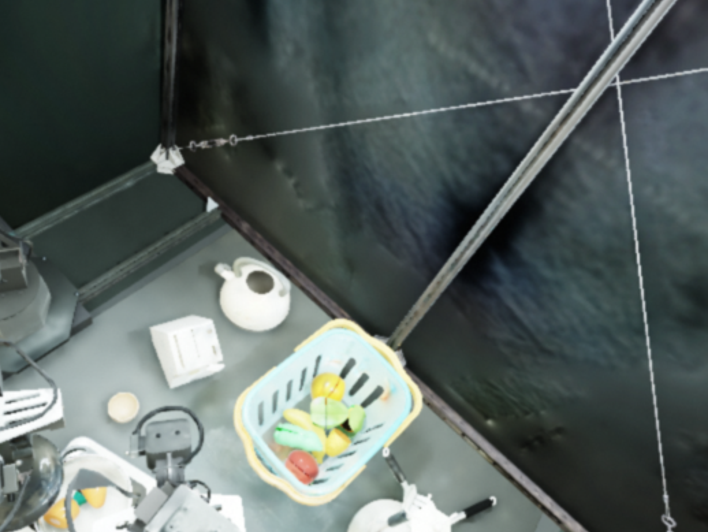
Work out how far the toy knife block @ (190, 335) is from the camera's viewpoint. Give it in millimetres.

815 millimetres.

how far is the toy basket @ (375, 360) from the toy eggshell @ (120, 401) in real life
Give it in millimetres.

401 millimetres.

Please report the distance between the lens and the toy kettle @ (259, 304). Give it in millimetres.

956 millimetres.

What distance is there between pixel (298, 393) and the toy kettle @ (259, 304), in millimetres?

165 millimetres.

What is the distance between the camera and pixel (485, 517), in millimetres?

930 millimetres.

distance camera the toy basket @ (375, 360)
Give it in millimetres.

894 millimetres.

